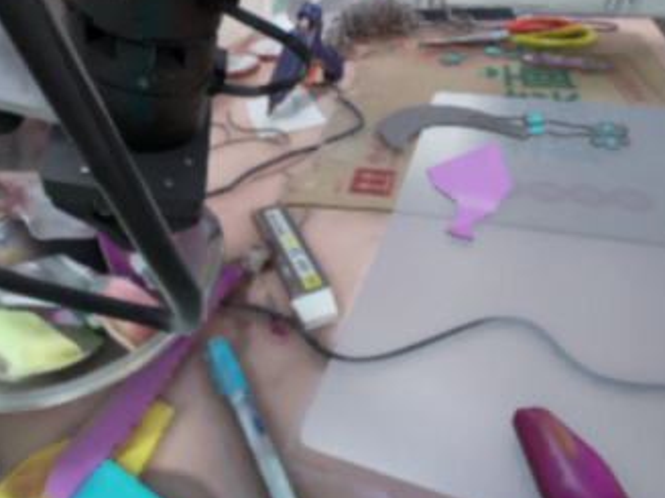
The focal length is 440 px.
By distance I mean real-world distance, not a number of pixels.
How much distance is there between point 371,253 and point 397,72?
1.094 feet

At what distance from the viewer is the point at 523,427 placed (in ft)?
0.660

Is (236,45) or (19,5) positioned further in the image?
(236,45)

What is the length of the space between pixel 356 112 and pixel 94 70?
1.101 feet

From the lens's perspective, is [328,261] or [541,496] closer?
[541,496]

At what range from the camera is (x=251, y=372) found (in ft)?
0.817

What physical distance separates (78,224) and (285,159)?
20.5 centimetres

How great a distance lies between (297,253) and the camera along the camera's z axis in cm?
30.7

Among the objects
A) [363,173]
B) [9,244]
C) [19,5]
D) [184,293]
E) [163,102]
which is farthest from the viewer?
[363,173]

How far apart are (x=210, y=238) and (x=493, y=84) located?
411mm

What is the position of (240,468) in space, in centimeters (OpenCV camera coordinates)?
(-4.5, 10.6, 21.1)

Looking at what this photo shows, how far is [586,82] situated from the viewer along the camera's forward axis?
20.02 inches

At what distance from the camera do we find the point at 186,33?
15.1 centimetres

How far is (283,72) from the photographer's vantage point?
457 millimetres

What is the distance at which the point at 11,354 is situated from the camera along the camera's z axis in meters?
0.210

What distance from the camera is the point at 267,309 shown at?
274 millimetres

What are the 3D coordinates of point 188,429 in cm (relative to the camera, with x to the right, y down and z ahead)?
(-7.6, 9.4, 22.6)
